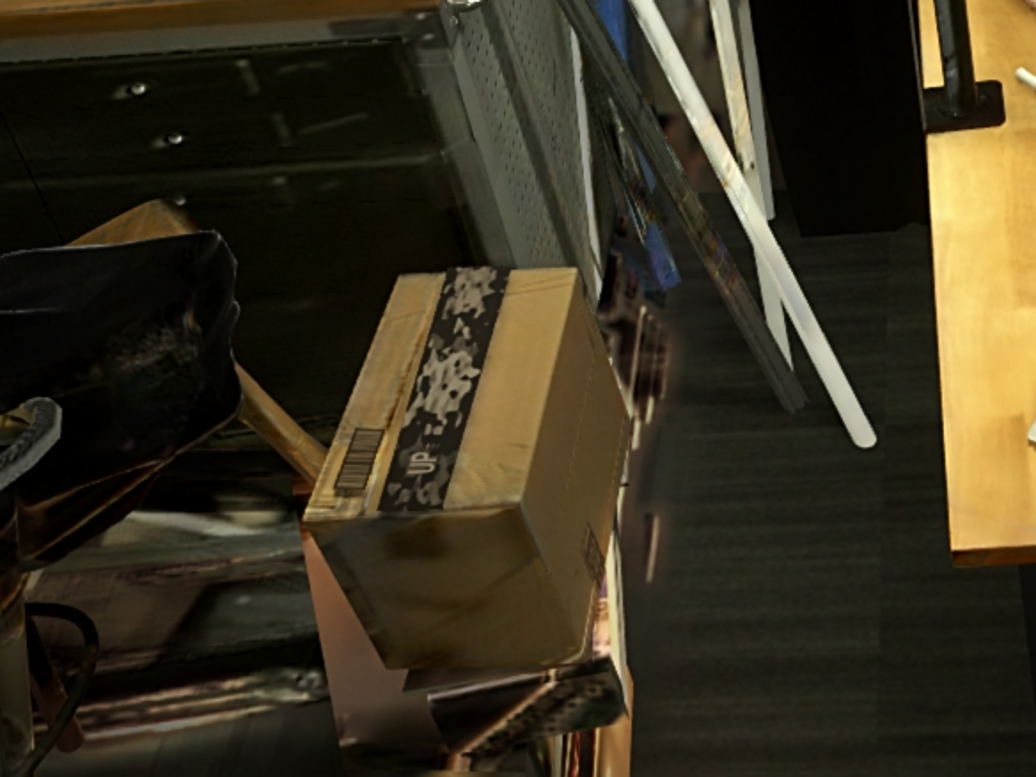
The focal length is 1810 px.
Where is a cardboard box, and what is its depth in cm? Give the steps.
Position in the image: (451, 469)
Edge pixels: (430, 668), (506, 266)
Apparent size = sqrt((506 - 430)^2 + (668 - 266)^2) = 409 px
Real size ≈ 41.8 cm
Distance from the camera = focal length * real size / apparent size = 1810 * 41.8 / 409 = 185.0 cm
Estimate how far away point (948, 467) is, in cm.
153.2
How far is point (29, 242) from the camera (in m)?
2.546
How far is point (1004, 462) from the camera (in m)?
1.526
